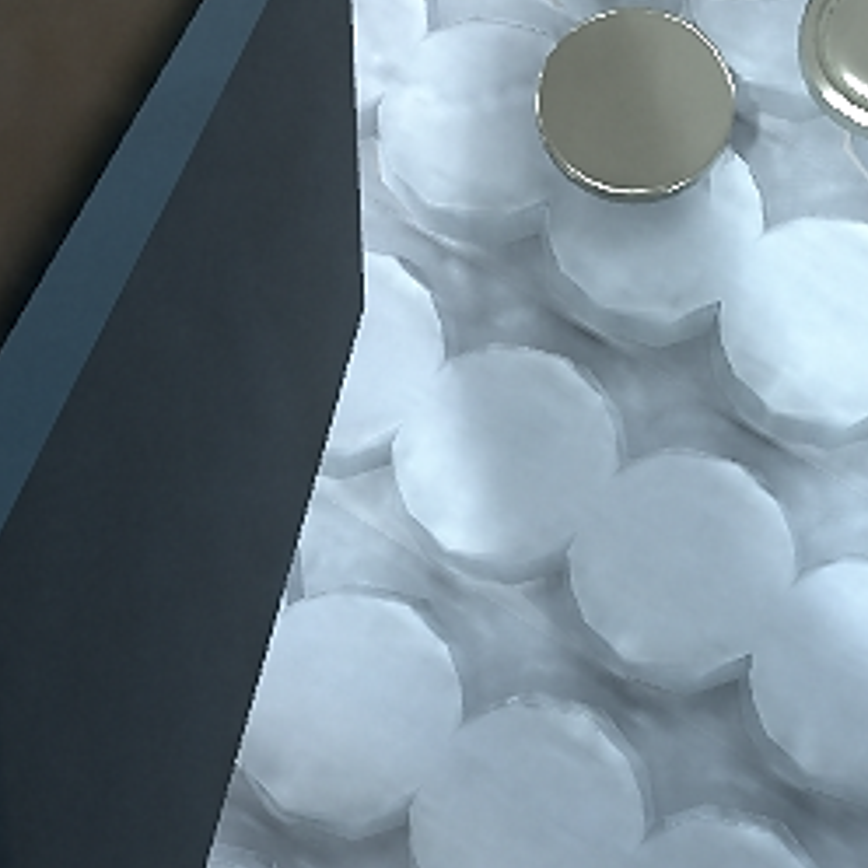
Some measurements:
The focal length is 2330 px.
### How wide is the silver button battery at (652, 120), for grasping purposes? Report lengths in inches. Use a full sentence.
The real-world width of the silver button battery at (652, 120) is close to 0.4 inches.

### At what distance from the camera does the silver button battery at (652, 120) appear? Report lengths in inches. Use a full sentence.
By my estimate, the silver button battery at (652, 120) is 5.2 inches from the camera.

